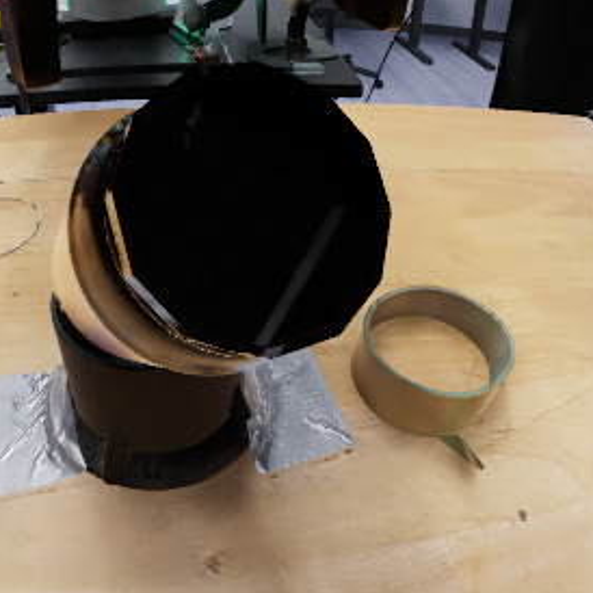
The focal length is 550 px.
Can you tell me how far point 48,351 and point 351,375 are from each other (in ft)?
0.52

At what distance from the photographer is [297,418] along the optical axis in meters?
0.26

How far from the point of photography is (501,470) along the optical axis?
0.804 feet

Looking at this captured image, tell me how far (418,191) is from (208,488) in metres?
0.29

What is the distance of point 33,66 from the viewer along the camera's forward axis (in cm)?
8.3

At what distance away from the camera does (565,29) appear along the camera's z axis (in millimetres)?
750

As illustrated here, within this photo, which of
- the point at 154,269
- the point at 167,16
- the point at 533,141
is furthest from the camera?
the point at 167,16

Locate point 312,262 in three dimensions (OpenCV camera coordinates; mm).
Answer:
(3, -7, 117)

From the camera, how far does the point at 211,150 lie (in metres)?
0.11

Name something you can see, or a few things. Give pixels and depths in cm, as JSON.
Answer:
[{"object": "tape roll", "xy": [442, 416], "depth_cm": 24.5}, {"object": "dark jar", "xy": [213, 202], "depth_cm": 10.8}]

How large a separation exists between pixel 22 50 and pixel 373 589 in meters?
0.21

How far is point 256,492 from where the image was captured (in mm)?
226

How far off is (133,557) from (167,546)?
1.5cm

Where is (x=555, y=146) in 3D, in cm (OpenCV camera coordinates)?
(28.4, -15.0, 53.3)

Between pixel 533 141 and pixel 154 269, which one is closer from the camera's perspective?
pixel 154 269

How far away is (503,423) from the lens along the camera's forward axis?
266mm

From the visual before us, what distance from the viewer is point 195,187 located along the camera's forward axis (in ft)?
0.35
